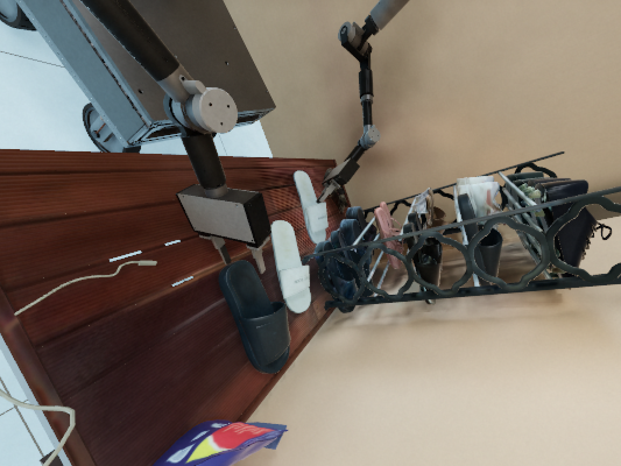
> Check which of the white slide seen at column 303, row 184 and the black slide seen at column 241, row 292 is farther from the camera.
the white slide
> Estimate the real-world distance between the black slide seen at column 241, row 292 and the white slide seen at column 303, row 184.
48.5 centimetres
> does the camera sit more than 100 centimetres from the spot at pixel column 100, row 89
Yes or no?
no
> Pick the farther one: the spot at pixel column 202, row 196 or the spot at pixel column 68, row 56.
the spot at pixel column 68, row 56
> farther from camera: the spot at pixel column 136, row 15 than the spot at pixel column 480, row 290? Yes or no?
no
> Check whether the distance from the camera to the spot at pixel column 30, row 12 is below 30 centimetres. Yes or no?
no
